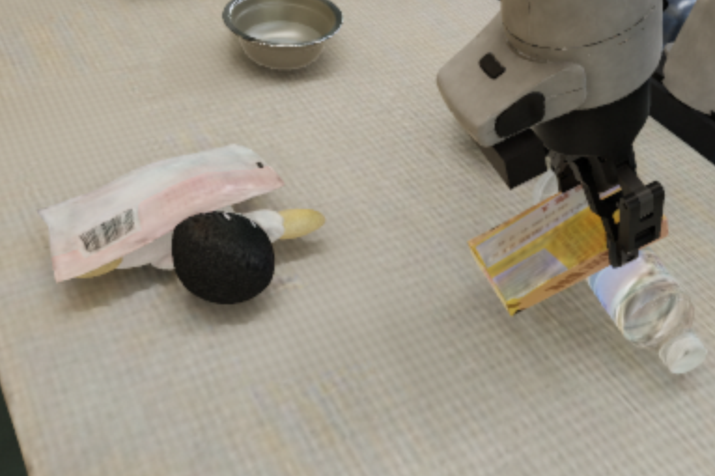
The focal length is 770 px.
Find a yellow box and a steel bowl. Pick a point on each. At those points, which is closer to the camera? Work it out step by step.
Yellow box: pixel (547, 266), depth ~ 58.4 cm
Steel bowl: pixel (286, 23), depth ~ 92.4 cm
Compare the depths: 58.4 < 92.4
Closer to the camera: yellow box
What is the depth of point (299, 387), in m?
0.585
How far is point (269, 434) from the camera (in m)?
0.556
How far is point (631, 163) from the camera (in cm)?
50.1
